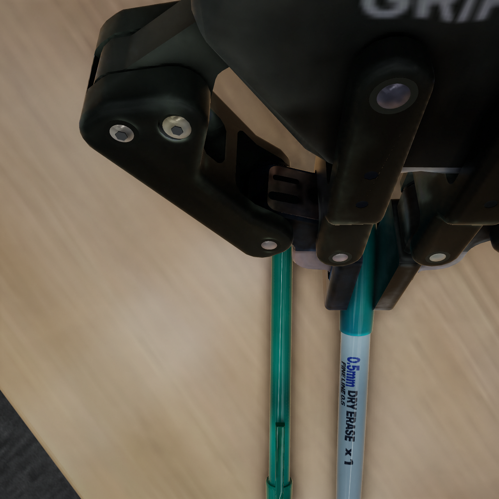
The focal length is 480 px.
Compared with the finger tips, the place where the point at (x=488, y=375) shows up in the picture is lower.
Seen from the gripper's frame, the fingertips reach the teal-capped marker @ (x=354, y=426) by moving 0.000 m to the left, 0.043 m down and 0.027 m forward.
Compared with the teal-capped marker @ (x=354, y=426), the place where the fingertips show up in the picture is higher.
